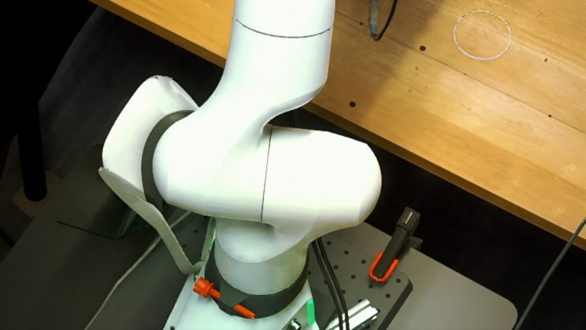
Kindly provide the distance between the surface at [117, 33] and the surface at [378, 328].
about 1.35 m
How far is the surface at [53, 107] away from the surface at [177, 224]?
about 1.11 m
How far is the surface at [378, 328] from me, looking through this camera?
about 2.94 m
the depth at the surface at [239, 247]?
about 2.67 m
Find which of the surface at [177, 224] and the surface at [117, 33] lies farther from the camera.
the surface at [117, 33]
